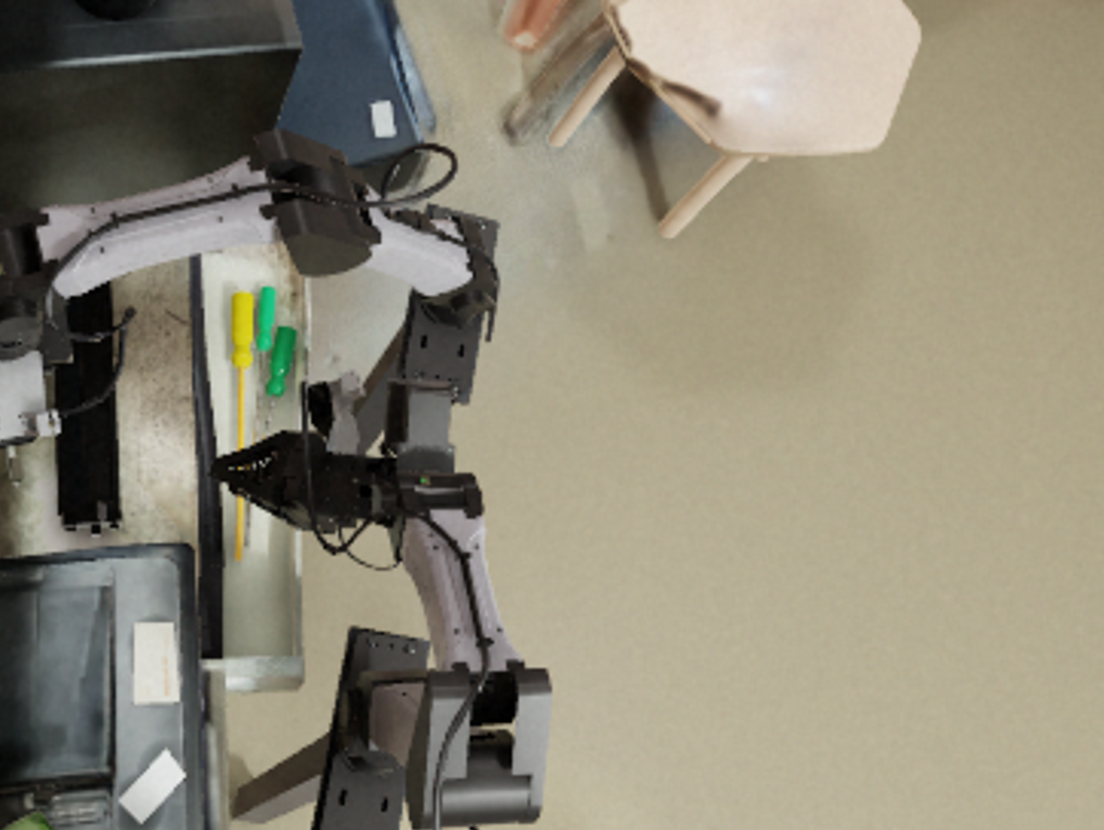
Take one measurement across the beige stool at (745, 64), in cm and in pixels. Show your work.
Real size: about 45.3 cm
Edge pixels: (604, 11), (890, 119)
Size in the image = sqrt((890 - 604)^2 + (119 - 11)^2) = 306 px
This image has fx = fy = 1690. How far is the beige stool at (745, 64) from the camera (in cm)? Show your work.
Distance = focal length * real size / size in the image = 1690 * 45.3 / 306 = 250.2 cm
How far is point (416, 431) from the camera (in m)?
1.44
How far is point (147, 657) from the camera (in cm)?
136.2
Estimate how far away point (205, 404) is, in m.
1.75
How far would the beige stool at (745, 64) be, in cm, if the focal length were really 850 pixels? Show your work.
Distance = focal length * real size / size in the image = 850 * 45.3 / 306 = 125.8 cm
